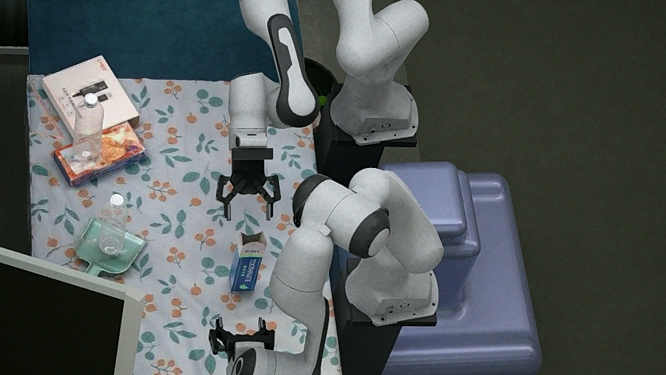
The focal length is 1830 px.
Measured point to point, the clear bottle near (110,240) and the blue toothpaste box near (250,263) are 0.3 m apart.
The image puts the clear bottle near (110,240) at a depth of 4.2 m.
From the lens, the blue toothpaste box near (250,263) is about 4.2 m away.
